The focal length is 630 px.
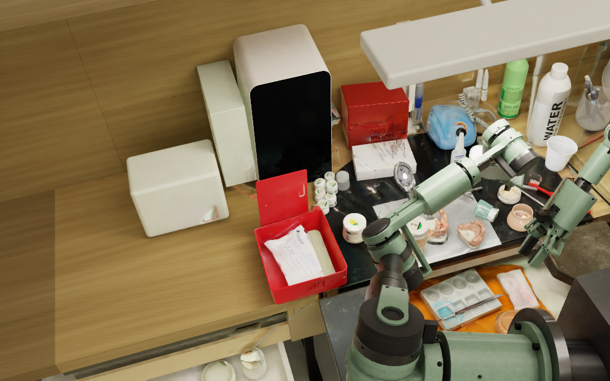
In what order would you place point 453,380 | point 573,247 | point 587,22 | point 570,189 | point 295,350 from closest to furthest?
point 453,380 < point 587,22 < point 570,189 < point 573,247 < point 295,350

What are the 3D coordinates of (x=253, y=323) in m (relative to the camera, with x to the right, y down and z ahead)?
(-0.124, 0.320, 1.507)

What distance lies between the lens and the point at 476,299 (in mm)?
1618

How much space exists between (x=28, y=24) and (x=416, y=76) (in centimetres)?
74.1

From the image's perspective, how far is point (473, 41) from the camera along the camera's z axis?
1.038 m

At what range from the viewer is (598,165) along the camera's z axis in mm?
1354

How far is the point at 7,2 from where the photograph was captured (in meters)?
1.215

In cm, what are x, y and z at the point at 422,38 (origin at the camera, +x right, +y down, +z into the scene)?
(19.6, -25.4, 105.3)

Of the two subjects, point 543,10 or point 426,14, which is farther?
point 426,14

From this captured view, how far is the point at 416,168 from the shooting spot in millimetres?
1708

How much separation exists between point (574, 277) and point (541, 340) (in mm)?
766

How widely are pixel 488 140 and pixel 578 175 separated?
59.6cm

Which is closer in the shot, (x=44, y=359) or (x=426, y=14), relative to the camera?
(x=44, y=359)

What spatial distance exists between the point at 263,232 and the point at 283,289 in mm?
190

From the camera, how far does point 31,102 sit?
61.79 inches

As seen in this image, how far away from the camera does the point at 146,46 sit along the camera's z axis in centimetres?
154.8

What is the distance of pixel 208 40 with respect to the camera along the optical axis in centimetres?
158.3
